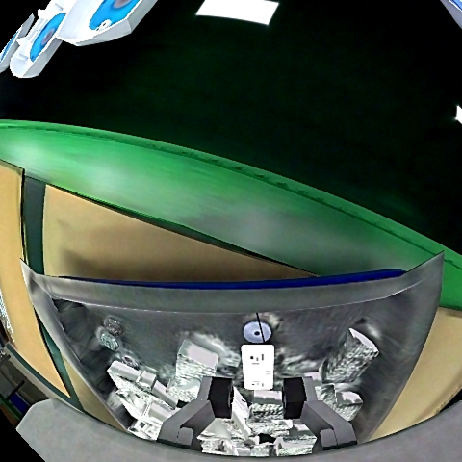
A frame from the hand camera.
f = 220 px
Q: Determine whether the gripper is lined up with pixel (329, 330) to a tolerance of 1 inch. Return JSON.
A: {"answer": false}
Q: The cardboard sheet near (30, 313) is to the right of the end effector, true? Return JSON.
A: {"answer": false}
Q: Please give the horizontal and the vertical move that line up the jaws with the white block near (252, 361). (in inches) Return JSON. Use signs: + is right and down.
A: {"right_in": -0.1, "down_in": -0.1}
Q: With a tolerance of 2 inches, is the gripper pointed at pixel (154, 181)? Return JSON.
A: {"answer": false}
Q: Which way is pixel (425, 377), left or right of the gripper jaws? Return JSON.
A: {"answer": "right"}
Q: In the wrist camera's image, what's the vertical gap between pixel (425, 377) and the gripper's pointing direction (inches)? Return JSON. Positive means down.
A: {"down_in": 3.3}
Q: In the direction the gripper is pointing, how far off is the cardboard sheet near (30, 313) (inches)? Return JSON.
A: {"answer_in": 1.2}
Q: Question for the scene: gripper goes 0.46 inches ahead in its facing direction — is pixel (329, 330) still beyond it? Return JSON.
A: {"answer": true}
